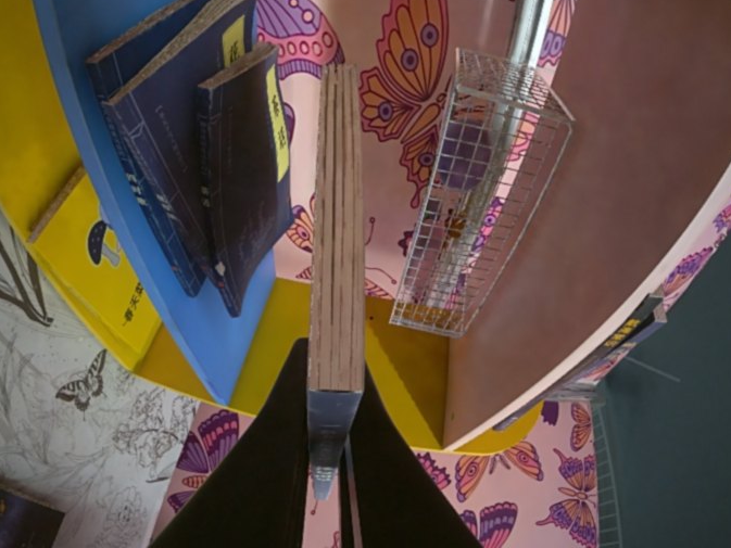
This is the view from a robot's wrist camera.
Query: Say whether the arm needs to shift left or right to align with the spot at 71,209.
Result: left
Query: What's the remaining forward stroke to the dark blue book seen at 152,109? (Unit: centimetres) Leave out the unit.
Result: 8.6
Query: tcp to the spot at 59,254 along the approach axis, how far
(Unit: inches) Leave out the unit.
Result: 4.4
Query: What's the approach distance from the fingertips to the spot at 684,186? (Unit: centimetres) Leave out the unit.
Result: 3.6
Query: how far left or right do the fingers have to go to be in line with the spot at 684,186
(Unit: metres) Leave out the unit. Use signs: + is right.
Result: 0.146
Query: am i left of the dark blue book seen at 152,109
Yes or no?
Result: no
